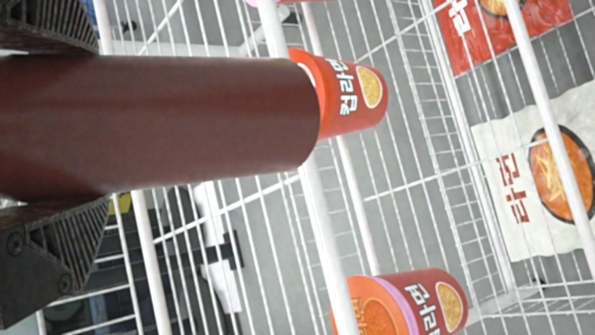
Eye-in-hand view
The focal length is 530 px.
<question>Which one is less deep in the scene, the white wire rack at (x=556, y=148) or pixel (x=29, y=302)?</question>
<answer>pixel (x=29, y=302)</answer>
<question>need distance the white wire rack at (x=556, y=148) to pixel (x=171, y=296)</question>
<answer>161.8 centimeters</answer>
<question>How far back from the lens is pixel (x=232, y=203)?</question>
<answer>149.9 centimeters</answer>
<question>Can you estimate how far pixel (x=29, y=302) is from pixel (x=65, y=284)?</question>
<answer>1.7 centimeters</answer>
<question>Answer this for the image: pixel (x=65, y=284) closer to the camera than pixel (x=97, y=321)? Write 1 for yes and 0 for no.</question>
<answer>1</answer>
<question>Where along the depth axis is pixel (x=328, y=324), counting from the camera?</question>
<answer>121.6 centimeters</answer>
